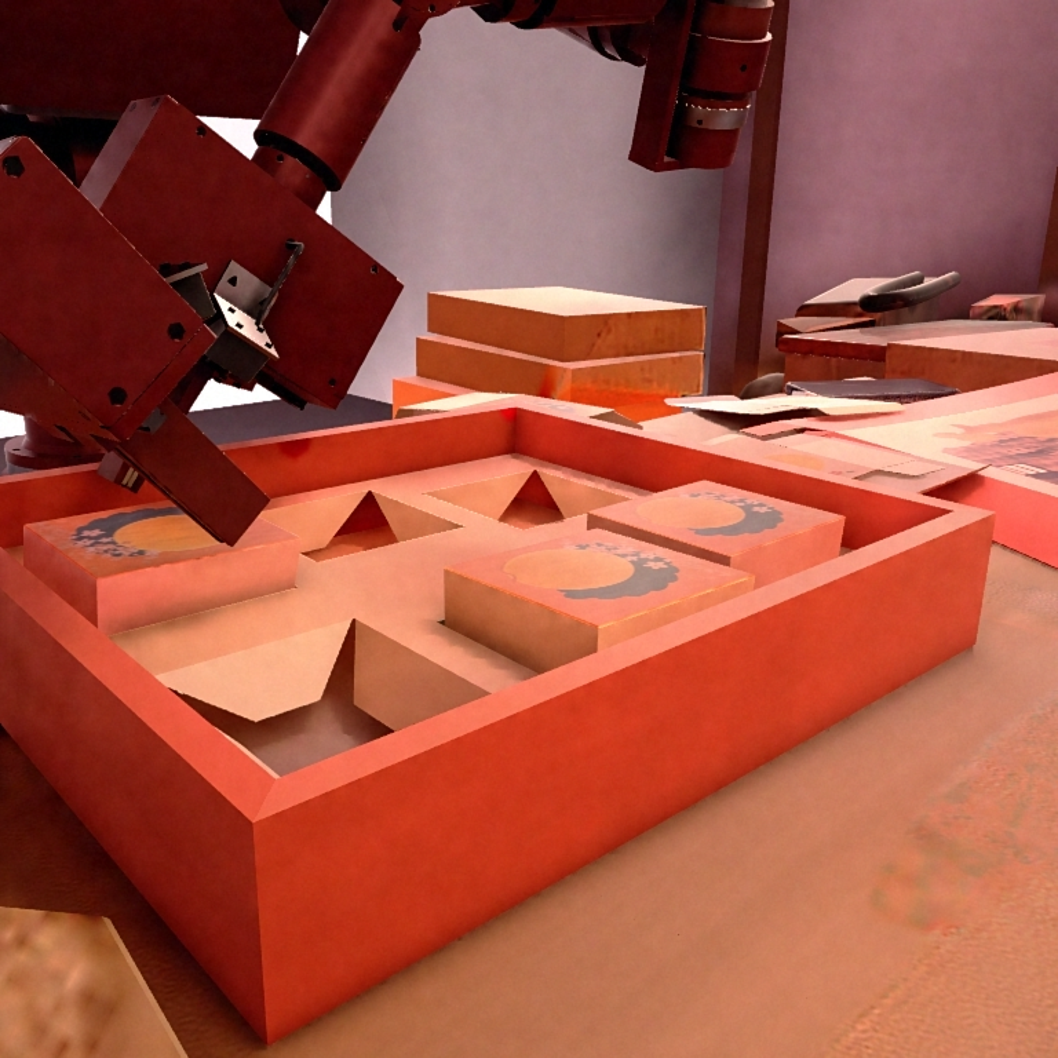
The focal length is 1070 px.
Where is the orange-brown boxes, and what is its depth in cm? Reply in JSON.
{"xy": [521, 324], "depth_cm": 177.7}
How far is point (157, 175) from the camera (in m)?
0.451
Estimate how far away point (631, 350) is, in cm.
177.9
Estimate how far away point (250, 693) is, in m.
0.379
